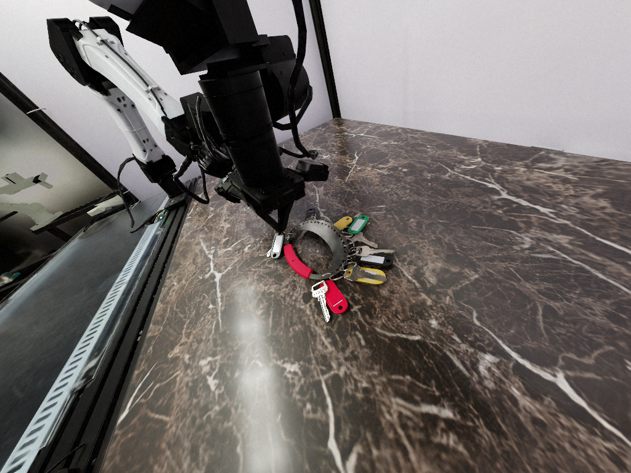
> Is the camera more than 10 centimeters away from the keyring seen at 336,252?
Yep
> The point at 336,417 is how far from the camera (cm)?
About 15.6 centimeters
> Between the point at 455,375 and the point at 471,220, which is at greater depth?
The point at 471,220
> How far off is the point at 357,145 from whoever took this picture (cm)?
About 57.2 centimeters
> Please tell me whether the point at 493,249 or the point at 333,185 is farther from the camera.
The point at 333,185
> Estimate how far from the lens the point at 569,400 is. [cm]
About 12.8 centimeters
